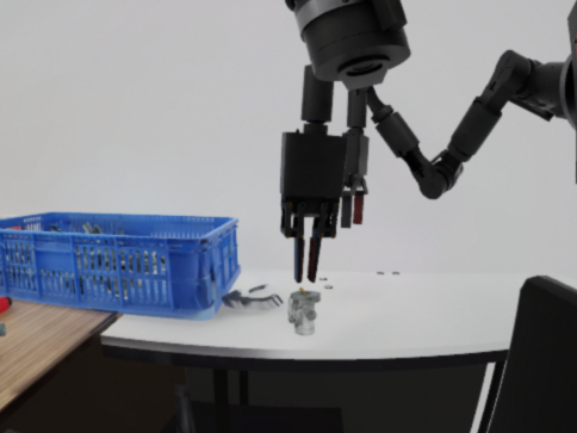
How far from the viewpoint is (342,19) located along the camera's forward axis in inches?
7.75

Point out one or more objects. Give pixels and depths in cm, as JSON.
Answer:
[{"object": "blue crate", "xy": [188, 282], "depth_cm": 60.8}]

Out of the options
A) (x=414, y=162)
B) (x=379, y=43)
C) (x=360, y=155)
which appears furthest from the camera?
(x=414, y=162)

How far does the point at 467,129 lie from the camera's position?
2.505ft

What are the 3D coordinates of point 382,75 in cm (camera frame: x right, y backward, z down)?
(6.6, -25.0, -10.1)

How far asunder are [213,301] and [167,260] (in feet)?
0.399

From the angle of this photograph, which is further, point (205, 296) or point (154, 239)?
point (205, 296)

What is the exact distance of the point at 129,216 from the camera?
3.239 feet

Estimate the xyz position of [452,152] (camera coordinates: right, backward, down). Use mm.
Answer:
(387, -825, -155)

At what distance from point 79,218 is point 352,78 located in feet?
3.273

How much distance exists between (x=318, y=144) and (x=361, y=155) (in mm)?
330

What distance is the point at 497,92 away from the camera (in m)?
0.675

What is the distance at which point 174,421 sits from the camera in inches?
35.66

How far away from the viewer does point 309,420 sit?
3.132ft

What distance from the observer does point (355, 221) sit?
928 mm

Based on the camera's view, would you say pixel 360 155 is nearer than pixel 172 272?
No

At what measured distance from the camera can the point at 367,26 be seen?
0.195 m

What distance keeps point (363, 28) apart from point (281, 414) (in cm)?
104.2
